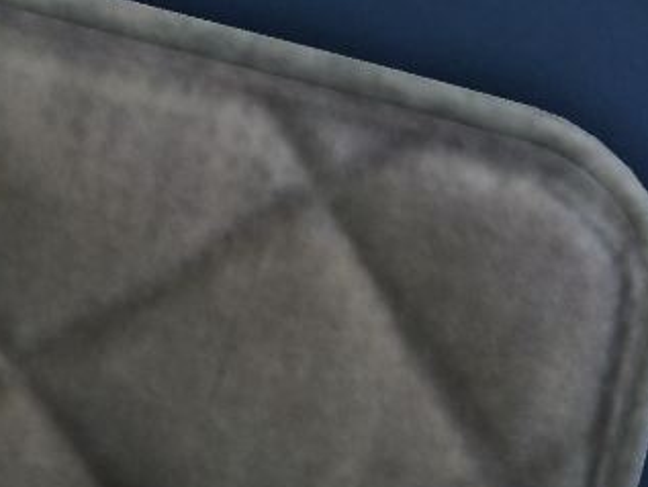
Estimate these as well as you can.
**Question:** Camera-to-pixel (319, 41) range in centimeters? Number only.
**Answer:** 15.4

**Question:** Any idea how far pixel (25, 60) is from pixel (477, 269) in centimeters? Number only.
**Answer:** 7.3

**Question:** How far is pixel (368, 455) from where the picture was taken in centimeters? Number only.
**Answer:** 14.8

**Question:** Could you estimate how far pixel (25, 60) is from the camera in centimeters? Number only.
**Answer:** 13.7

